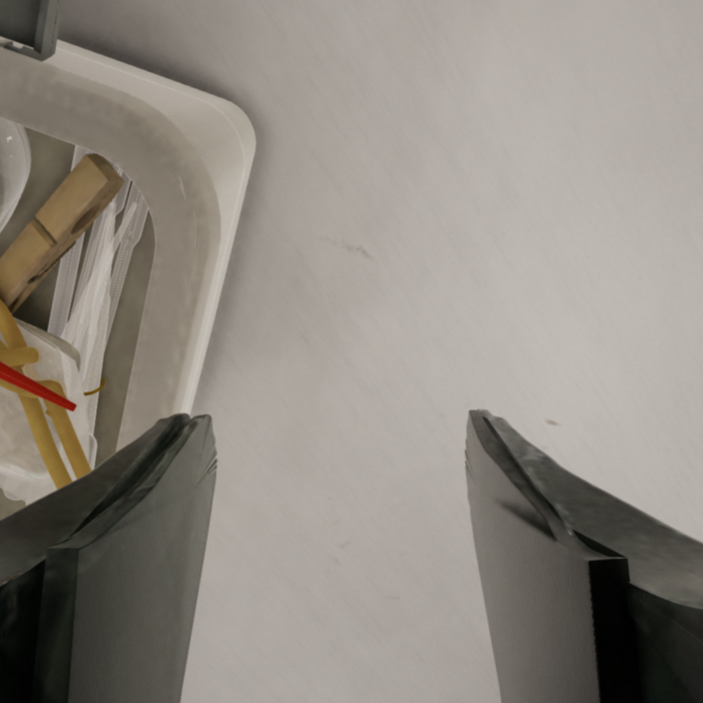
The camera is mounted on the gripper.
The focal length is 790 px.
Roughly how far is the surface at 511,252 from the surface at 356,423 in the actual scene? Approx. 10.8 cm
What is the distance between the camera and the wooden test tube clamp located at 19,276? Approx. 32.2 cm
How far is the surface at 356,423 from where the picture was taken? Approx. 37.0 cm
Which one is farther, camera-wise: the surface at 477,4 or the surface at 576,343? The surface at 576,343
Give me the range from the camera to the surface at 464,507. Approx. 38.1 cm
